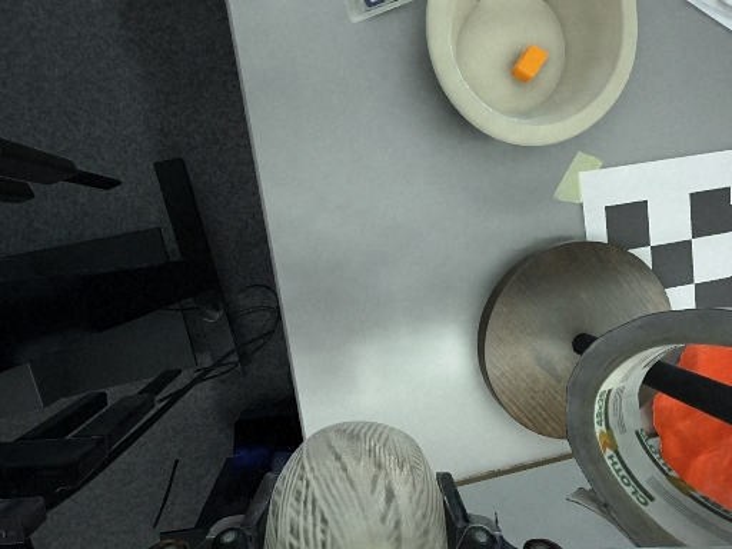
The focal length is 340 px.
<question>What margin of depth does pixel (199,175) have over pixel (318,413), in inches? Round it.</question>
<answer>26 in</answer>
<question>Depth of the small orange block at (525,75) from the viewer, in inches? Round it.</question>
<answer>10 in</answer>
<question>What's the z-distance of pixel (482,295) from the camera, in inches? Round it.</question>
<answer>11 in</answer>
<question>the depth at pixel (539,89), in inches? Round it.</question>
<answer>11 in</answer>
